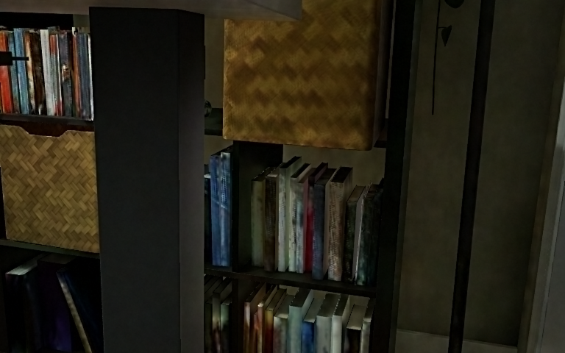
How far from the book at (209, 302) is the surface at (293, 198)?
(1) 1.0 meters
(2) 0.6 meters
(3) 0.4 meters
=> 3
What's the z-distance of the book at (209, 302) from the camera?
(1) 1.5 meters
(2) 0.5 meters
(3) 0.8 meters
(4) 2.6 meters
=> 1
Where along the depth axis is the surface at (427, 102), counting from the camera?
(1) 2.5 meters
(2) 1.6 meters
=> 2
